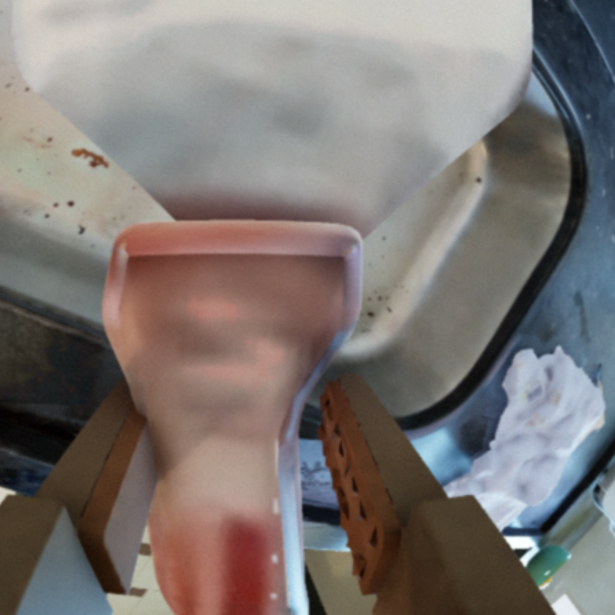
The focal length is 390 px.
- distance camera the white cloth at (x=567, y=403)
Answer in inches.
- Close to 13.4 inches.
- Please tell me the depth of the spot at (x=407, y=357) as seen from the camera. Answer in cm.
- Roughly 41.4 centimetres.
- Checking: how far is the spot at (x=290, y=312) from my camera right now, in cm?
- Roughly 4.9 centimetres from the viewpoint.
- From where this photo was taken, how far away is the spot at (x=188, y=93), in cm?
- The camera is 4.8 centimetres from the spot at (x=188, y=93).
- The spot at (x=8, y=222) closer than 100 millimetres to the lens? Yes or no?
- No.
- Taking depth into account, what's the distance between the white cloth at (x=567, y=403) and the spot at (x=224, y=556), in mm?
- They're about 407 millimetres apart.
